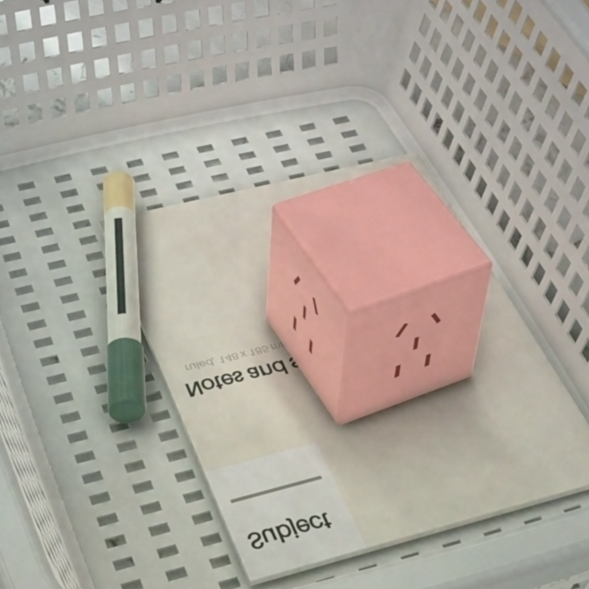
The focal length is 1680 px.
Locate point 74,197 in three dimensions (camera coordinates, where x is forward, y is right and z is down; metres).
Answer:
(0.696, -0.091, -0.040)

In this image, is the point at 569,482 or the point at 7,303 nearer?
the point at 569,482

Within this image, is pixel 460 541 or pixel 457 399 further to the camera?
pixel 457 399

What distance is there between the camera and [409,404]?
0.622 m

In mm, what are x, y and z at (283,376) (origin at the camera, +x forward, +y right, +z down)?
(628, -4, 30)

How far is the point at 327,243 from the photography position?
0.591 meters

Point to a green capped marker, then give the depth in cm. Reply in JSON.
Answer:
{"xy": [125, 314], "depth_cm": 63.0}

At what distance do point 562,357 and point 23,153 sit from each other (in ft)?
0.795

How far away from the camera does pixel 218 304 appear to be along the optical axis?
65.2 centimetres

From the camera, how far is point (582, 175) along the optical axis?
0.620m

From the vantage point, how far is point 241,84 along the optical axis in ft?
2.400

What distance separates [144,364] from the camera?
2.082 feet

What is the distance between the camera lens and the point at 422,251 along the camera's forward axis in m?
0.590

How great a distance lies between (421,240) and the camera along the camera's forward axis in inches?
23.39

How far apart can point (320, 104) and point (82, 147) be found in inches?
4.26

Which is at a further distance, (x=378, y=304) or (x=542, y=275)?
(x=542, y=275)

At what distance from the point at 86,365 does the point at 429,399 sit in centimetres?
12.9

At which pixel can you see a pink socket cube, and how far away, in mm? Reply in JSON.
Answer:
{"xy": [379, 288], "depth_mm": 577}

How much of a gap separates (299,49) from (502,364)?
0.180m
